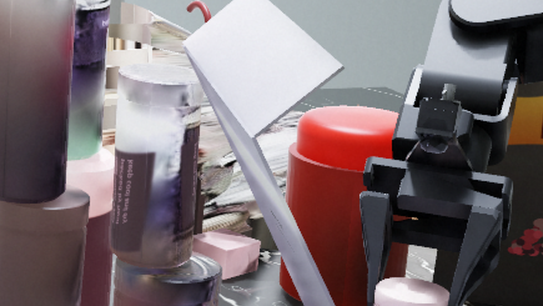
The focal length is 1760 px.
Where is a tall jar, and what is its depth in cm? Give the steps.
Position in the image: (145, 150)
Edge pixels: (148, 268), (159, 108)
Size in the image = √((159 − 148)² + (268 − 108)²) = 160 px
True size ≈ 10.8 cm
Distance = focal length × true size / size in the image = 1760 × 10.8 / 160 = 118.8 cm
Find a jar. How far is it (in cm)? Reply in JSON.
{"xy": [18, 291], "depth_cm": 112.2}
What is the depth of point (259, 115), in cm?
93.3
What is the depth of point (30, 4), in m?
1.055
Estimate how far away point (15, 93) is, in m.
1.074
